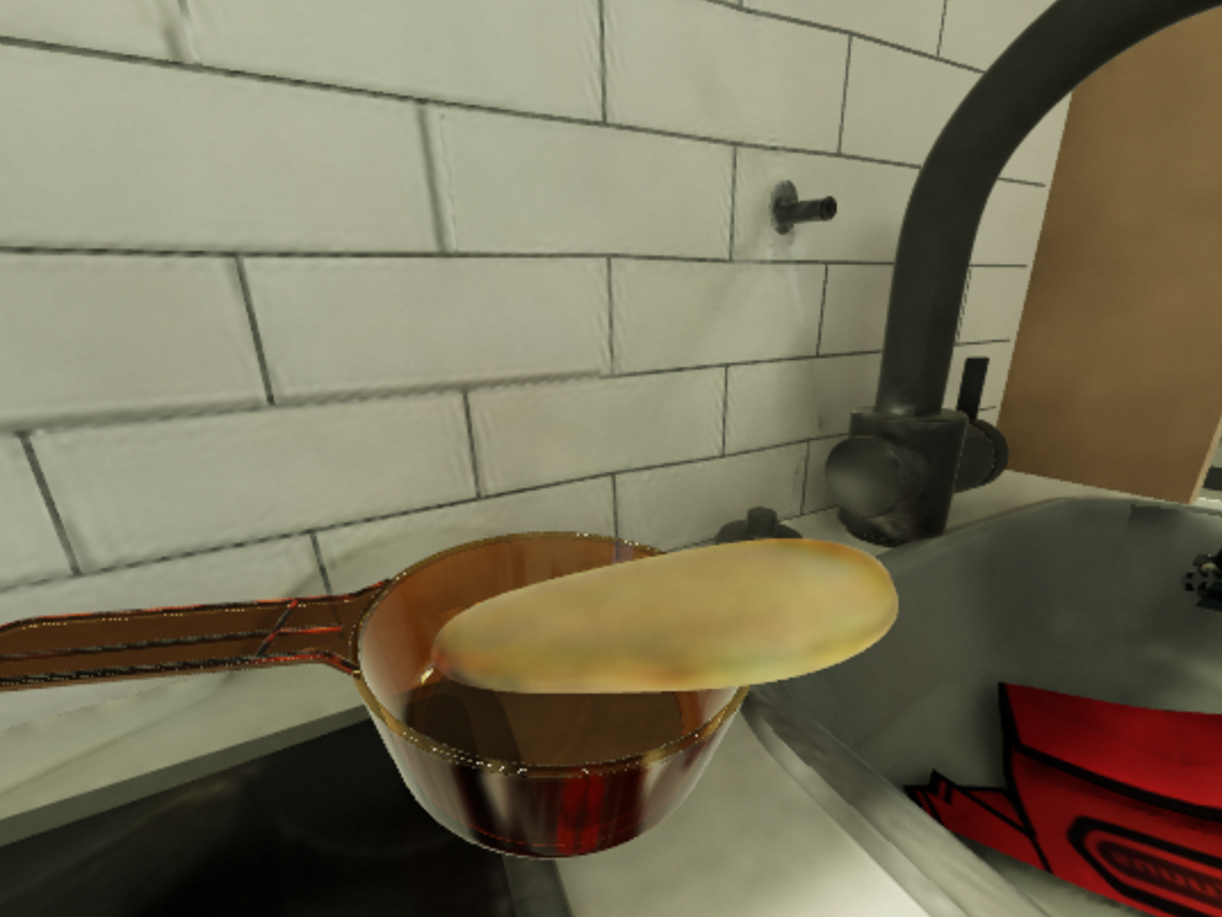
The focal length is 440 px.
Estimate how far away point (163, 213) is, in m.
0.099
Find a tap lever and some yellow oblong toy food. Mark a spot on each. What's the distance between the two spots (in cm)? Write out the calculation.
Tap lever: at (974, 363), depth ≈ 18.3 cm
Yellow oblong toy food: at (769, 614), depth ≈ 6.3 cm
Difference across the image ≈ 15.1 cm
Depth difference = 18.3 - 6.3 = 12.0 cm
Distance = √(difference across the image² + depth difference²) = √(15.1² + 12.0²) = 19.3 cm
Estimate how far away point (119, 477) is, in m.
0.108
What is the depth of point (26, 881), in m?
0.074
